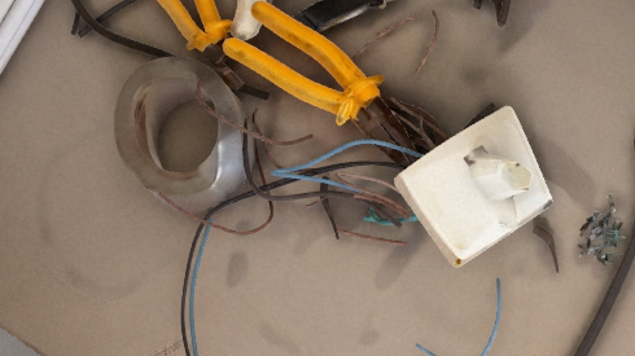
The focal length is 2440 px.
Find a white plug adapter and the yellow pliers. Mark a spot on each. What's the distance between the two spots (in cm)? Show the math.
White plug adapter: pixel (499, 181), depth ≈ 176.5 cm
Yellow pliers: pixel (325, 55), depth ≈ 188.6 cm
Gap across the image ≈ 17.0 cm
Depth gap = 188.6 - 176.5 = 12.1 cm
Total distance = sqrt(gap across the image^2 + depth gap^2) = sqrt(17.0^2 + 12.1^2) = 20.9 cm
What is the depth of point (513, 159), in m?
1.803
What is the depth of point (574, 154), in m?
1.832
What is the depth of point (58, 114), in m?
1.989
